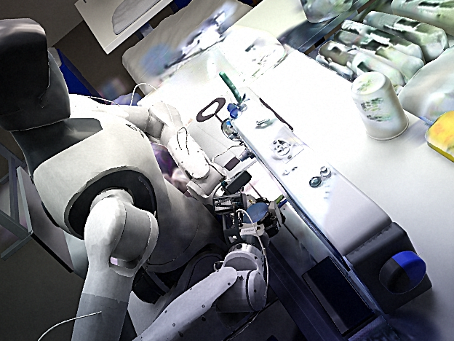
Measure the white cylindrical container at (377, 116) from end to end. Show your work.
True size ≈ 17.6 cm
Endpoints: (363, 74), (393, 139)
Size in pixels = √((393 - 363)² + (139 - 74)²) = 72 px
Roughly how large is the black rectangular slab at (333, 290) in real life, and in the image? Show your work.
True size ≈ 16.0 cm
Endpoints: (315, 265), (359, 326)
Size in pixels = √((359 - 315)² + (326 - 265)²) = 75 px
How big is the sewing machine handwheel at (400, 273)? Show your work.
True size ≈ 7.3 cm
Endpoints: (386, 289), (418, 256)
Size in pixels = √((418 - 386)² + (289 - 256)²) = 46 px
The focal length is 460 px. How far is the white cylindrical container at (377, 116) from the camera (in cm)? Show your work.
Distance = focal length × true size / size in pixels = 460 × 17.6 / 72 = 112.4 cm
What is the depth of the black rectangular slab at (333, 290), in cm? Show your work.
Distance = focal length × true size / size in pixels = 460 × 16.0 / 75 = 98.1 cm
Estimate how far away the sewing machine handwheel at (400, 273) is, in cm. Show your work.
Distance = focal length × true size / size in pixels = 460 × 7.3 / 46 = 73.0 cm
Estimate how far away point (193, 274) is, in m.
1.335
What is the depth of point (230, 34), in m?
1.838
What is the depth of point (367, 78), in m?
1.072
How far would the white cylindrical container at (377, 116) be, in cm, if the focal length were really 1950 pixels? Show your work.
Distance = focal length × true size / size in pixels = 1950 × 17.6 / 72 = 476.7 cm
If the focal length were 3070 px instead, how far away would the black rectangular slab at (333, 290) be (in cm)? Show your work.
Distance = focal length × true size / size in pixels = 3070 × 16.0 / 75 = 654.9 cm
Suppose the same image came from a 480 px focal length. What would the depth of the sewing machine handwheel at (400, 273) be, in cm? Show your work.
Distance = focal length × true size / size in pixels = 480 × 7.3 / 46 = 76.2 cm
